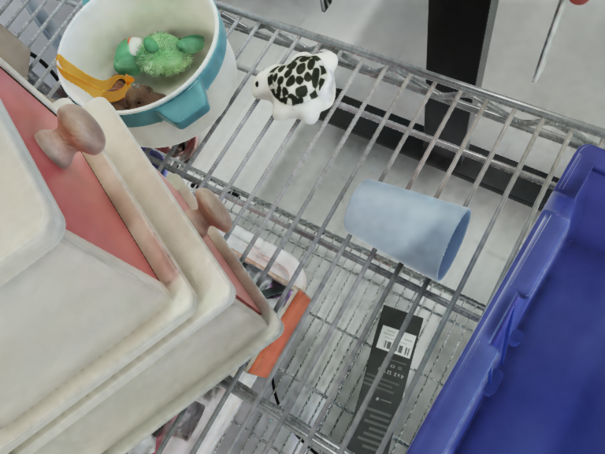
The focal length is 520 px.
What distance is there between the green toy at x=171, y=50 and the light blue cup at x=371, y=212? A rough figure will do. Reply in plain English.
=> That's roughly 22 centimeters.
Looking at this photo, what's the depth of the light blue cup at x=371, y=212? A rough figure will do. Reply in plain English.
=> About 31 centimeters from the camera.
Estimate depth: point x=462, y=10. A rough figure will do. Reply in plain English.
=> I'd say 66 centimeters.
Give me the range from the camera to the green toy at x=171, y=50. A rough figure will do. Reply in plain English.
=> I'd say 41 centimeters.
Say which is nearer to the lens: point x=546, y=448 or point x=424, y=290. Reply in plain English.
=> Pretty sure it's point x=546, y=448.
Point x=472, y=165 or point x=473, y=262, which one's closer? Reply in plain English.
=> It looks like point x=473, y=262 is nearer.
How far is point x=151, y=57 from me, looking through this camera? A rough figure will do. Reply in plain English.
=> Estimated at 41 centimeters.
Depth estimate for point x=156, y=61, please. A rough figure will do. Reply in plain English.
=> About 41 centimeters.
